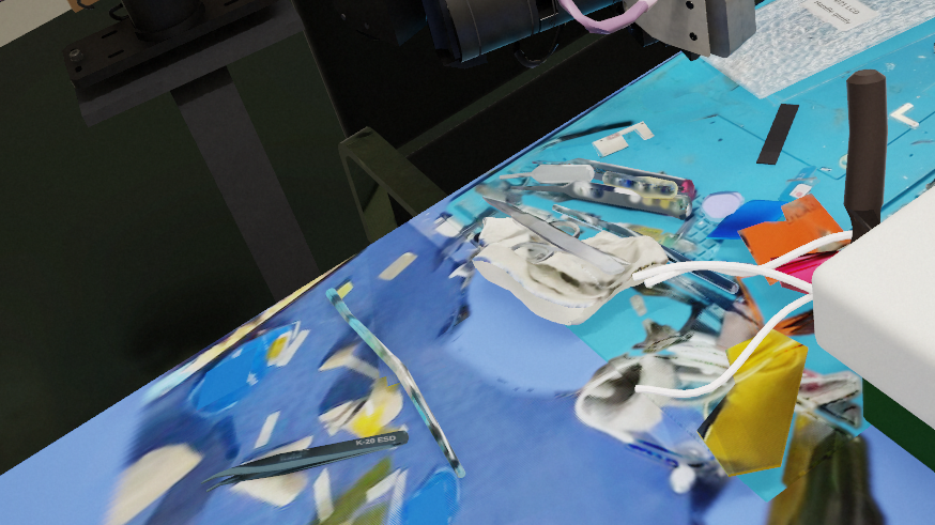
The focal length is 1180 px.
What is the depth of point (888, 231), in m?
0.53
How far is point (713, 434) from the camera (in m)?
0.58
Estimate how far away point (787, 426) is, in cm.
57.5
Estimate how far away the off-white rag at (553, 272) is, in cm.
69.7
